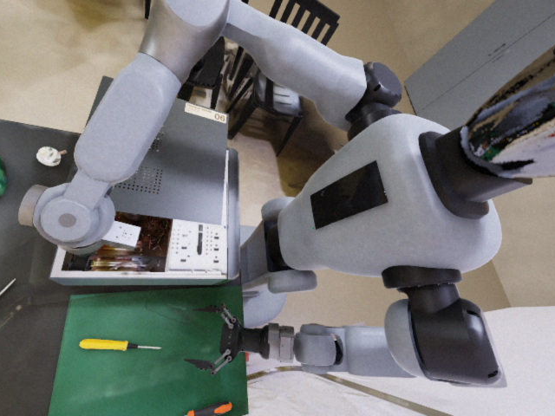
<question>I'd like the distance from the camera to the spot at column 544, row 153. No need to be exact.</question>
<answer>about 25 cm</answer>
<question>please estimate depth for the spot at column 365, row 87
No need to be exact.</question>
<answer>about 45 cm</answer>
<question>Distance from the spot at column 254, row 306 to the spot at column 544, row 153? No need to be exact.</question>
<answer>about 121 cm</answer>
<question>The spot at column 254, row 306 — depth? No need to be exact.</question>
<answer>about 126 cm</answer>
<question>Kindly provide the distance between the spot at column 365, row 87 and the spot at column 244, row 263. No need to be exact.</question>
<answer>about 79 cm</answer>
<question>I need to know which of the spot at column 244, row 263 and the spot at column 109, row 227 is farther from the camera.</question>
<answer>the spot at column 244, row 263</answer>
